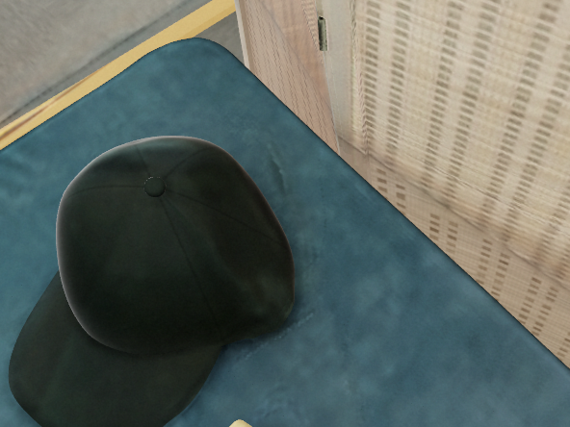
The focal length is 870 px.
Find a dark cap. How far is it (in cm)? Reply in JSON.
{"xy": [191, 240], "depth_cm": 64.8}
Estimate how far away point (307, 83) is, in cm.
102.7
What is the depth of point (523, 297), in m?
0.982
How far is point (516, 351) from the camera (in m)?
0.711
